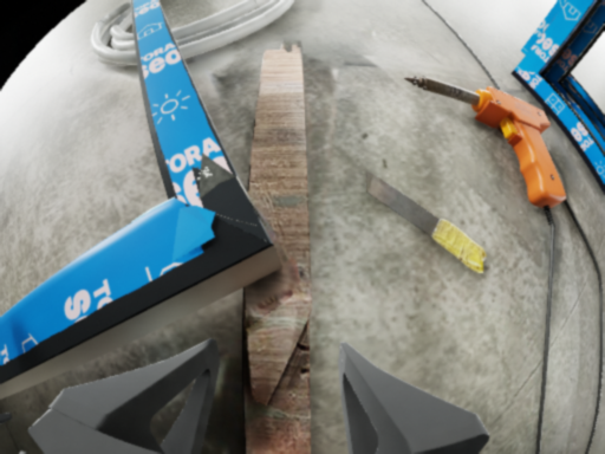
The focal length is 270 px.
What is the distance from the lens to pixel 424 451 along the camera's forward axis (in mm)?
34

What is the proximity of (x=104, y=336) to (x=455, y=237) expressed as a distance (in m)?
0.23

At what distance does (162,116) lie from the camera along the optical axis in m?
0.13

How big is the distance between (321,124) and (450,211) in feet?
0.43

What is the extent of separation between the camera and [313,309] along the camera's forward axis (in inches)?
6.82

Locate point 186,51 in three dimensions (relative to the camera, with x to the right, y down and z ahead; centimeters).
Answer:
(-13.0, -19.7, 24.1)

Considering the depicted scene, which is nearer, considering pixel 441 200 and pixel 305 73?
pixel 441 200

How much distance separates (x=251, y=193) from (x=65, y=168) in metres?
0.23

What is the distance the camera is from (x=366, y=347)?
0.541 feet

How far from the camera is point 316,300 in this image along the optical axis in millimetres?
175

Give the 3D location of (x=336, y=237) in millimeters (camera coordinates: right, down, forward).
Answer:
(24, 7, 190)

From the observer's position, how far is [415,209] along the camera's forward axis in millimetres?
196

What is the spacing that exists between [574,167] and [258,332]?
421 mm

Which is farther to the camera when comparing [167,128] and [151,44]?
[151,44]

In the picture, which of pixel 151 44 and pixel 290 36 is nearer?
pixel 151 44

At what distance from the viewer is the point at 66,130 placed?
228mm

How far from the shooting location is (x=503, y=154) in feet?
0.73
